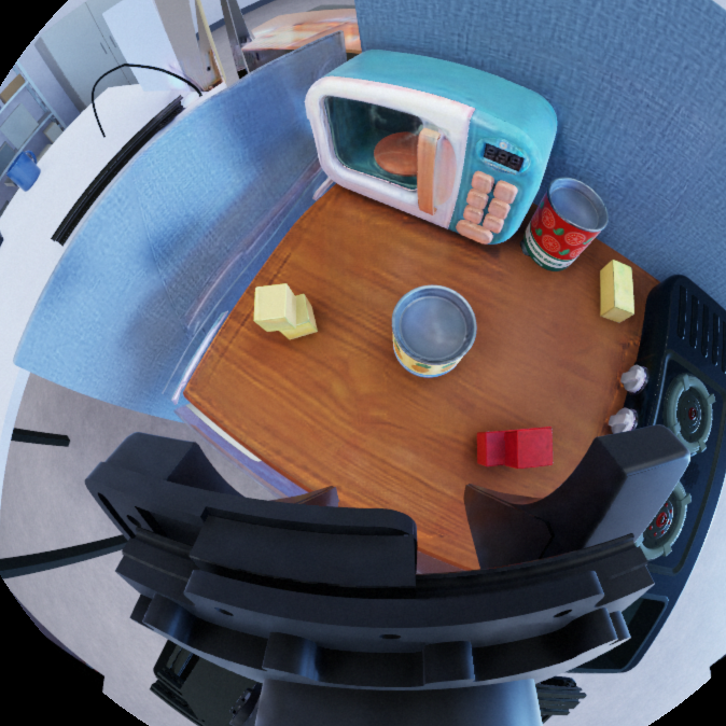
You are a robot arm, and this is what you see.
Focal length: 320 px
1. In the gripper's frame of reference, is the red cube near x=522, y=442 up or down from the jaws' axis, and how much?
down by 2.5 cm
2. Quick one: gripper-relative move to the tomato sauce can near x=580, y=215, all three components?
right by 17.4 cm / up by 13.4 cm / forward by 18.1 cm
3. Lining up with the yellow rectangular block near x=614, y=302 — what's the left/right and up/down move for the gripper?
right by 22.3 cm / up by 5.2 cm
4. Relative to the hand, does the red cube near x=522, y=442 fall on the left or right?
right
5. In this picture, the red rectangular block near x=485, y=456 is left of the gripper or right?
right
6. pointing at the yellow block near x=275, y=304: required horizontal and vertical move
left by 10.1 cm / up by 5.8 cm
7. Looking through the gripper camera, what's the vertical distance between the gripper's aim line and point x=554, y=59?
up by 27.9 cm
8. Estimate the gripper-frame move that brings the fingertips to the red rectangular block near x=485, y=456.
right by 6.9 cm / down by 5.4 cm / forward by 8.0 cm
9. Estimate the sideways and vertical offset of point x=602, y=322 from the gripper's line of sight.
right by 22.3 cm / up by 2.4 cm
